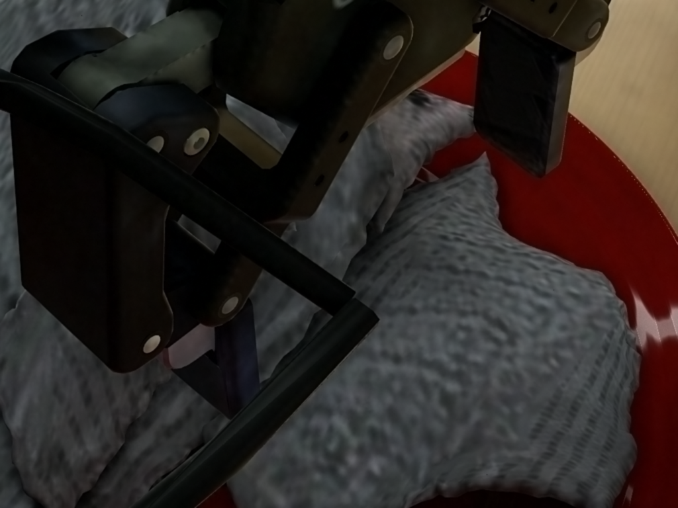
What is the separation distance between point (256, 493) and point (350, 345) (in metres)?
0.139

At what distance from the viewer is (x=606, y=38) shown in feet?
1.744

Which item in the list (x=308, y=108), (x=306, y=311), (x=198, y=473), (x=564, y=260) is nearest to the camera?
(x=198, y=473)

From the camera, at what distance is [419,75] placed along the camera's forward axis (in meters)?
0.340

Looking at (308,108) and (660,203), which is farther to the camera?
(660,203)

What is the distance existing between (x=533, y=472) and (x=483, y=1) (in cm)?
11.3

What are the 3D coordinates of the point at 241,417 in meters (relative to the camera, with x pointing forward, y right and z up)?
(0.257, -0.014, -0.023)

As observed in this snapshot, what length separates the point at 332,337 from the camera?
26.2 cm

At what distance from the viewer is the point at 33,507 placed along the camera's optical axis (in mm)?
396

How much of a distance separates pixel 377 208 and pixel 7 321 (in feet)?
0.286

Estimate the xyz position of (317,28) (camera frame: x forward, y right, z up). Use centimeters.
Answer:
(30.6, -0.4, 3.7)

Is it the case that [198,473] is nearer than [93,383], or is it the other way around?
[198,473]

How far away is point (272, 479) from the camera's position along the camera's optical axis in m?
0.395

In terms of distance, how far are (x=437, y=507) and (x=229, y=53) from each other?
166 millimetres

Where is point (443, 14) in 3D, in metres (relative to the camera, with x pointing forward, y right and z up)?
(0.333, 0.019, 0.043)

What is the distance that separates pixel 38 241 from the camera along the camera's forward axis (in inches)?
12.38

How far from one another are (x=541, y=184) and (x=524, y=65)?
0.283 ft

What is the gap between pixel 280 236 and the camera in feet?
1.090

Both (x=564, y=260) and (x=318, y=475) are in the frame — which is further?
(x=564, y=260)

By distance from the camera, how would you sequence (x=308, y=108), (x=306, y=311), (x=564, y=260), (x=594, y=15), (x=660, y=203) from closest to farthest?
(x=308, y=108), (x=594, y=15), (x=306, y=311), (x=564, y=260), (x=660, y=203)

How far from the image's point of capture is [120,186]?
28.6 centimetres

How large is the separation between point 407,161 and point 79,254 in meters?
0.151

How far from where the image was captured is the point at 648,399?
42.7cm
